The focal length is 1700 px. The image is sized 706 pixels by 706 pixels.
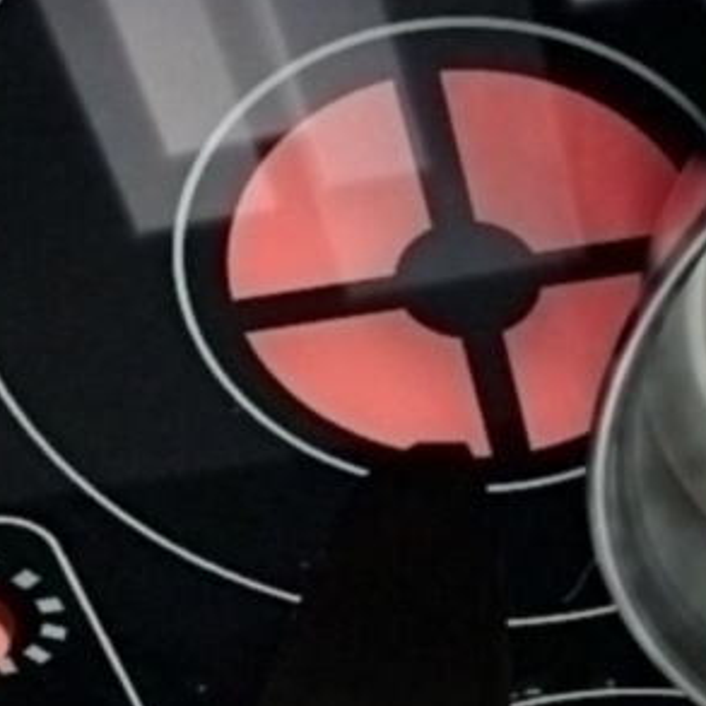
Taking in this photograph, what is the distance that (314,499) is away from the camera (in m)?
0.200

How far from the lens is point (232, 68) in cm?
16.5

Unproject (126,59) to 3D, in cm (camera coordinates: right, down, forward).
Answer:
(-2.1, -2.8, 16.5)

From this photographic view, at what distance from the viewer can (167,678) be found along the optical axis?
0.222 meters

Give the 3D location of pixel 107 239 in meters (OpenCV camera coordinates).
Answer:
(-0.025, -0.012, 0.179)

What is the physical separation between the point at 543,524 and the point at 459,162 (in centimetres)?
5.1

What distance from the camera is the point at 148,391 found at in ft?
0.627

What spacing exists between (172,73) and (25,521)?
6.5 centimetres

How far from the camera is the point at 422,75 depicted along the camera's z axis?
164mm

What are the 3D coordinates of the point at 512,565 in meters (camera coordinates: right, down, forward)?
(0.019, 0.026, 0.205)

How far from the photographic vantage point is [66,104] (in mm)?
169

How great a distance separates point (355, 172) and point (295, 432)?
36 mm

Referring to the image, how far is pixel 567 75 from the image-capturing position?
0.533ft

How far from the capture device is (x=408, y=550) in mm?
130

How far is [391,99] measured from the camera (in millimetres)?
166

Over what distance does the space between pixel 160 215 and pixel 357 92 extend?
25mm
